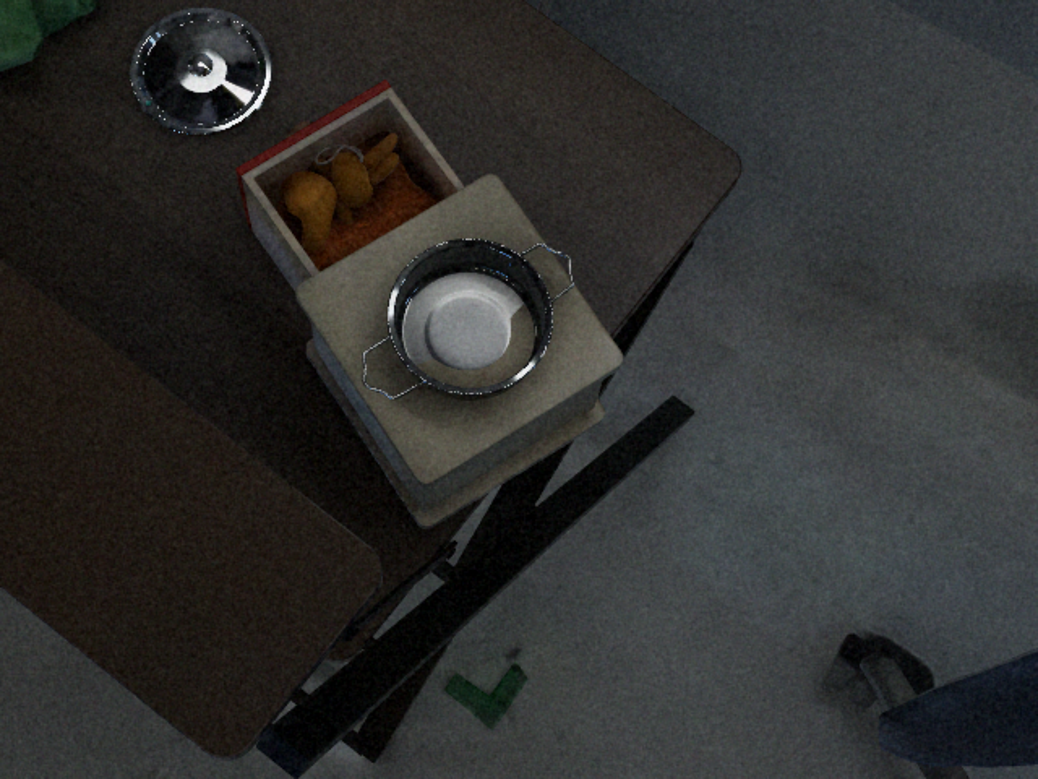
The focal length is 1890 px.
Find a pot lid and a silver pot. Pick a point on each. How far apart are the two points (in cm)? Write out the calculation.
Pot lid: pixel (224, 55), depth ≈ 131.5 cm
Silver pot: pixel (458, 279), depth ≈ 116.1 cm
Gap across the image ≈ 23.5 cm
Depth gap = 131.5 - 116.1 = 15.4 cm
Distance = sqrt(gap across the image^2 + depth gap^2) = sqrt(23.5^2 + 15.4^2) = 28.1 cm
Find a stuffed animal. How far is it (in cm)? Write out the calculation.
Location: (344, 180)
Edge pixels: (297, 217), (397, 137)
Size in the image = sqrt((397 - 297)^2 + (217 - 137)^2) = 128 px
Real size ≈ 8.3 cm
Distance from the camera = focal length * real size / size in the image = 1890 * 8.3 / 128 = 122.6 cm
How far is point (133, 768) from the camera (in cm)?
185.7
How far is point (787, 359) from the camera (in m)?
2.035
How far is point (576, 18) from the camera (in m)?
2.149
